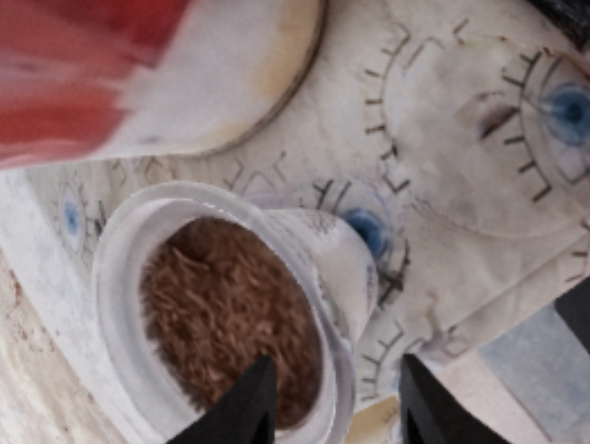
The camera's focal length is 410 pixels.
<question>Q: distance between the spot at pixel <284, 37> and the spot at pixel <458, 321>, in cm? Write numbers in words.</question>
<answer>Sixteen centimetres.</answer>
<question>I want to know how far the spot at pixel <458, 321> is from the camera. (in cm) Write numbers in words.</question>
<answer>Nineteen centimetres.</answer>
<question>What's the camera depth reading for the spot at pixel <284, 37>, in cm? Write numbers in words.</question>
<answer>Eighteen centimetres.</answer>
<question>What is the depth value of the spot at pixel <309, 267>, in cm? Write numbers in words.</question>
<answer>Eleven centimetres.</answer>
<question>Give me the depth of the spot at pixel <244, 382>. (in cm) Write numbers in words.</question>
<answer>Nine centimetres.</answer>
